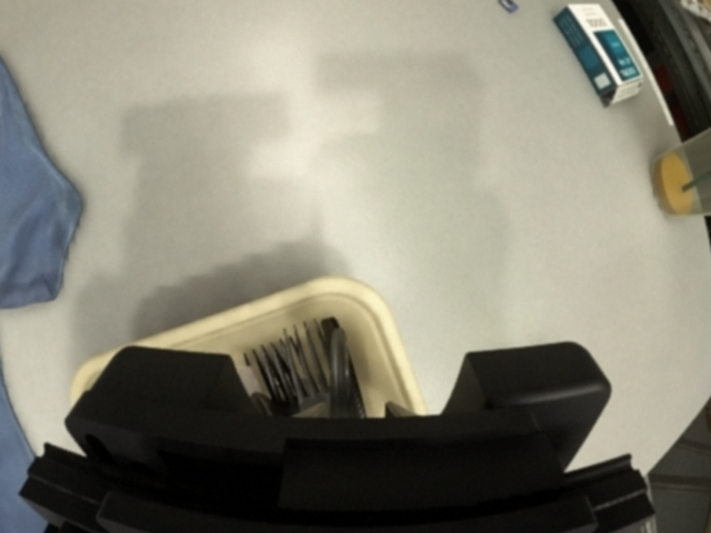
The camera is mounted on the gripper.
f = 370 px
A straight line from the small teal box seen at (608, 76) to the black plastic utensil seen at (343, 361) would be 314 mm long.
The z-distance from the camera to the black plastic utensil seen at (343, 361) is 162 mm.
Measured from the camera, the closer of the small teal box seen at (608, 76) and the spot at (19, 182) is the spot at (19, 182).
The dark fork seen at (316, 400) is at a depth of 177 mm.
